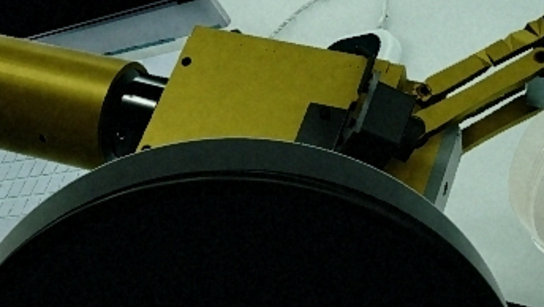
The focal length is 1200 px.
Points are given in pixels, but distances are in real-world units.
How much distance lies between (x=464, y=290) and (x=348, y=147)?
0.287 meters

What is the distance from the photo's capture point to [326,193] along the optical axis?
15.4cm

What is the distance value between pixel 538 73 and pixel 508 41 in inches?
0.73

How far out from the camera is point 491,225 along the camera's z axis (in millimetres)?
596

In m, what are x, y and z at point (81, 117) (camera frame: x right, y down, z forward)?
(-0.079, -0.015, 0.497)

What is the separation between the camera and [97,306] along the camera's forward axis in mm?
159

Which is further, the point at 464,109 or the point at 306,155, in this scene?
the point at 464,109

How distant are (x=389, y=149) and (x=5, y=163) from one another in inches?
23.24

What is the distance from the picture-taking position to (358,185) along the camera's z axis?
15.7cm

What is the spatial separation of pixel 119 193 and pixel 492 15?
0.563m

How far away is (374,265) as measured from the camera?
0.158 m

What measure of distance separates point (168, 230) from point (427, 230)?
0.034 m

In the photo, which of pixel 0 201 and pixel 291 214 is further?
pixel 0 201

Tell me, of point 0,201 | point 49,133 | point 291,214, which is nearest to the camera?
point 291,214

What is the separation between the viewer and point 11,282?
0.515 ft

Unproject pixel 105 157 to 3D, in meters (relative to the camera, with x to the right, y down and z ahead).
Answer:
(-0.071, 0.002, 0.511)

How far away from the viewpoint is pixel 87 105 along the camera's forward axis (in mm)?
496

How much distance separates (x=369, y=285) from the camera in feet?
0.521

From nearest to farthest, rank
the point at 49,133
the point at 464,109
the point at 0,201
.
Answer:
the point at 464,109
the point at 49,133
the point at 0,201

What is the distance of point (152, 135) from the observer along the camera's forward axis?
486 millimetres

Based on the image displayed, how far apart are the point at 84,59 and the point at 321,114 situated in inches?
4.30

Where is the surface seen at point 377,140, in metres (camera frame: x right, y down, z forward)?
(0.038, -0.005, 0.435)
